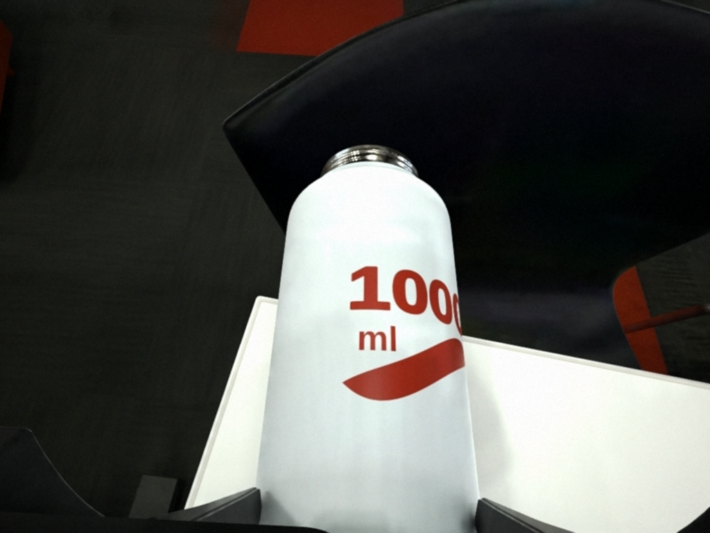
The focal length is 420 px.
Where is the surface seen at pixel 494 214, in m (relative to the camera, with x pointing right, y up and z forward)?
(0.158, 0.059, 0.471)

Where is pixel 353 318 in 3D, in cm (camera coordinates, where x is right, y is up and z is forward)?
(-0.1, -2.0, 16.2)

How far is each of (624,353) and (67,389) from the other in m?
1.066

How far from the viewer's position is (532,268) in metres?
0.554

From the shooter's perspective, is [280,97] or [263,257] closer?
[280,97]

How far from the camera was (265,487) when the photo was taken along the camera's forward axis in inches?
5.89

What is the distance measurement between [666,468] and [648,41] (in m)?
0.290

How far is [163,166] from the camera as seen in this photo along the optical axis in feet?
4.047

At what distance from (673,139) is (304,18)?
1586mm

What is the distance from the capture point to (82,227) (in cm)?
112.2

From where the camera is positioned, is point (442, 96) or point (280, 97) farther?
point (442, 96)

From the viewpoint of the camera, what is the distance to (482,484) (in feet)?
0.708

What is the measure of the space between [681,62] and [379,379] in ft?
1.134

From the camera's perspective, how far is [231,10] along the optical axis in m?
1.619

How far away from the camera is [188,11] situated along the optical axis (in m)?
1.607

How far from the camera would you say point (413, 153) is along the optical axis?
14.90 inches

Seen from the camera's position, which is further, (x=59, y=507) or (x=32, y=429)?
(x=32, y=429)
